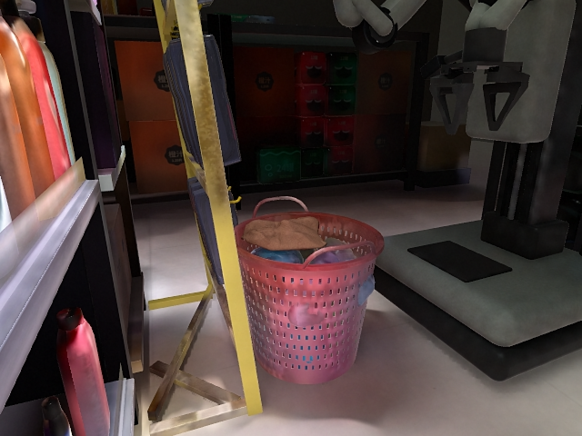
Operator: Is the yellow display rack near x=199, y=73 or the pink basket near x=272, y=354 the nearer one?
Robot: the yellow display rack
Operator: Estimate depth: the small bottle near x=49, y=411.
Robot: 40.4 cm
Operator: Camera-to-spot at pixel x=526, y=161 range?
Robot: 92.8 cm
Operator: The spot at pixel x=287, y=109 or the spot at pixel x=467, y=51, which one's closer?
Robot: the spot at pixel x=467, y=51
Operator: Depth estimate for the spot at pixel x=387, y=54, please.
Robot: 214.5 cm
